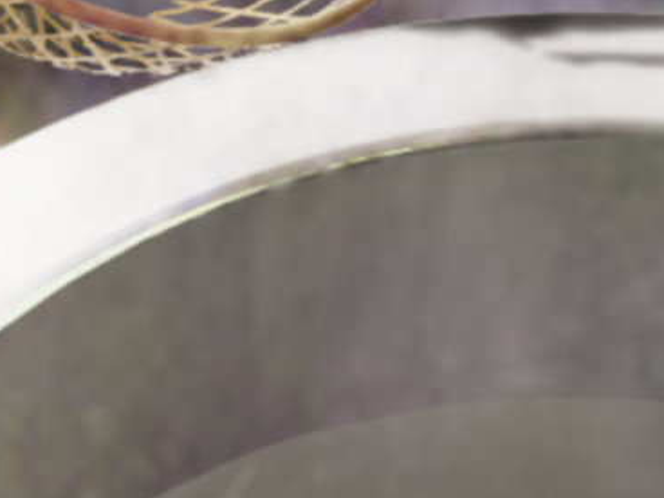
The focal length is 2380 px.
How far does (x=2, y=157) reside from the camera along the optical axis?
472 millimetres

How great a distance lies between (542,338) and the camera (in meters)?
0.534

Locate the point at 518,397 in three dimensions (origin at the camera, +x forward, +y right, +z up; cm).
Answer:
(55.0, 4.3, -3.5)

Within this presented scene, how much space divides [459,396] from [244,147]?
0.100 metres

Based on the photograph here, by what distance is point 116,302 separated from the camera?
18.53 inches

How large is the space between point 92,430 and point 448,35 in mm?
111

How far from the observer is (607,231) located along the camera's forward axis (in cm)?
50.8

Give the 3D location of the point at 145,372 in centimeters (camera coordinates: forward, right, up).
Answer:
(49.3, -3.9, -2.6)

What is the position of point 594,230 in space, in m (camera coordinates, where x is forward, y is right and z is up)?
(0.507, 0.056, 0.004)

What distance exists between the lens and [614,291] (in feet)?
1.715

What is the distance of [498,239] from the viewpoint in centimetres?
50.7

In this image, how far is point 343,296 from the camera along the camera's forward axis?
1.667 ft

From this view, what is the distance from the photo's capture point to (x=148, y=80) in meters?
0.492

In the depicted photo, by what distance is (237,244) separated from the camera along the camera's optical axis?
0.480 metres

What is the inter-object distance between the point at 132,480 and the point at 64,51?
0.310 feet
